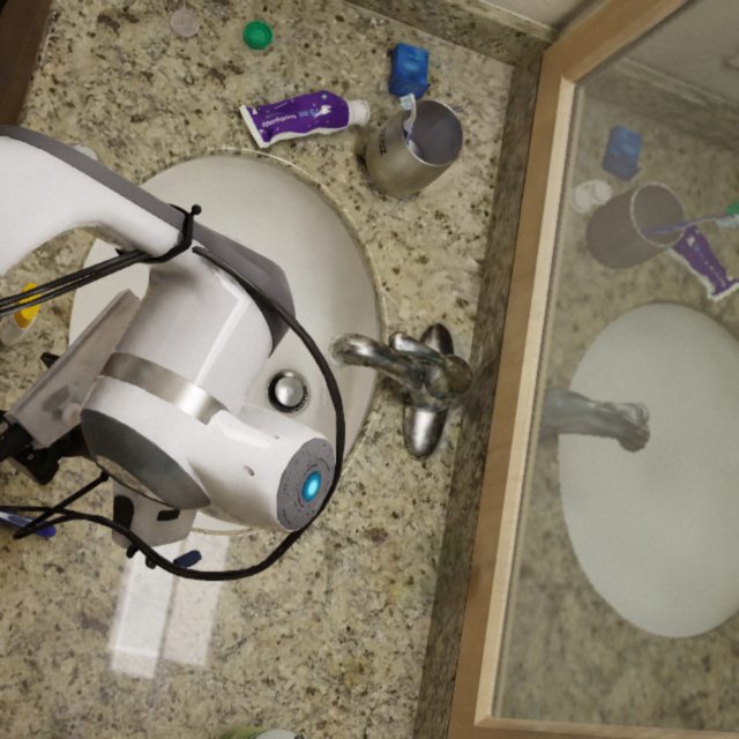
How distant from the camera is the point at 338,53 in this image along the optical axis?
1548 mm

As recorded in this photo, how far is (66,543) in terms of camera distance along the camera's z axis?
1.306 meters

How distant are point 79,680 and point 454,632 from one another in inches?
15.16

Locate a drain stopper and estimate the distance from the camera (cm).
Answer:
(286, 393), 158.5 cm

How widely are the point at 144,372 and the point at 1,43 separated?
3.636 feet

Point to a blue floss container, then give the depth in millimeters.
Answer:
(409, 81), 1543 millimeters

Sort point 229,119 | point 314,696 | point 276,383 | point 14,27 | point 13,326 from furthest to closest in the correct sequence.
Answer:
1. point 14,27
2. point 276,383
3. point 229,119
4. point 314,696
5. point 13,326

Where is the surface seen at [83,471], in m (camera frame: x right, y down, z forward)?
(-0.287, 0.103, 1.328)

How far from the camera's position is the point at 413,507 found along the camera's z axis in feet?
4.808

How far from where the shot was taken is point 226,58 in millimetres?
1488

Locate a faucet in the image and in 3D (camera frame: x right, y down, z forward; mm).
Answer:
[373, 355], at (4, -15, 1393)

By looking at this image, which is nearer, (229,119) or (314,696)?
(314,696)

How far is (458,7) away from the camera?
1.538 metres

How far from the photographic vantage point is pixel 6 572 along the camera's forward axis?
4.193 ft

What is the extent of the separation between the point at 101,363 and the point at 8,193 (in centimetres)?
26.3

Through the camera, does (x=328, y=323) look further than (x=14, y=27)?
No

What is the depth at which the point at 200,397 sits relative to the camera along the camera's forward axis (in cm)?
87.1

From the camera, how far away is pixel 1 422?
3.738 ft

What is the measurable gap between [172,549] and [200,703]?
0.157 m

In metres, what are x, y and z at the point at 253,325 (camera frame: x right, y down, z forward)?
(-0.078, -0.030, 0.893)

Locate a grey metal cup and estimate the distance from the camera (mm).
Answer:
(420, 163), 1435 mm
